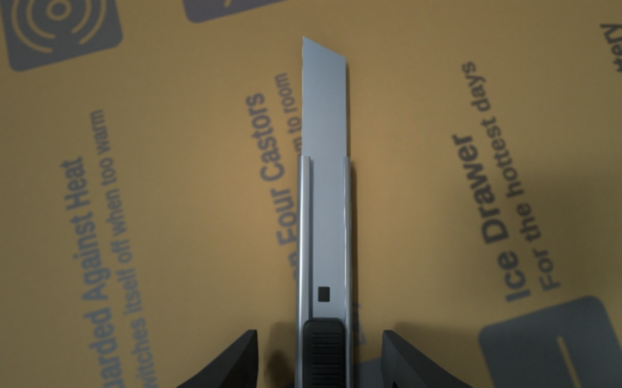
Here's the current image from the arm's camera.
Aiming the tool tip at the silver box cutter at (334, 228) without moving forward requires 5 mm to the right and 32 mm up.
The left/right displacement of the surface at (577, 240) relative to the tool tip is 91 mm to the right.
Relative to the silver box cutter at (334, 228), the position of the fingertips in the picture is lower.
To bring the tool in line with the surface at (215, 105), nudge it left.
